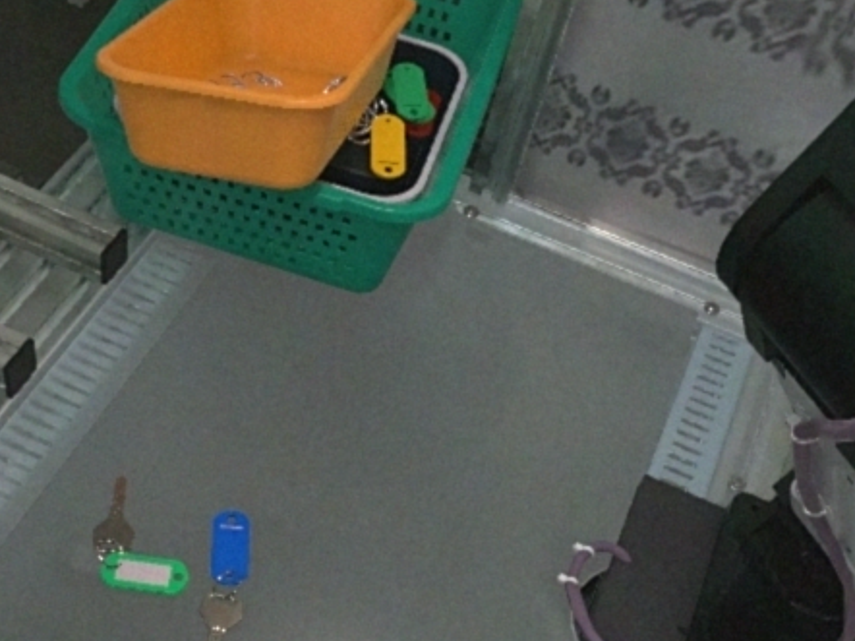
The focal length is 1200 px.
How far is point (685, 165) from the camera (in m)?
0.849
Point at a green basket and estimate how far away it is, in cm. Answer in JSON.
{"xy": [480, 22], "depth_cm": 93.5}
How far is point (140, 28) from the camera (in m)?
0.716
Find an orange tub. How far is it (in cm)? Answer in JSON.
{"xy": [279, 35], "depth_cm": 84.3}
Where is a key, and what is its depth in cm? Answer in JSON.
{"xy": [120, 564], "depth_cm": 68.9}
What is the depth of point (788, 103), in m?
0.784
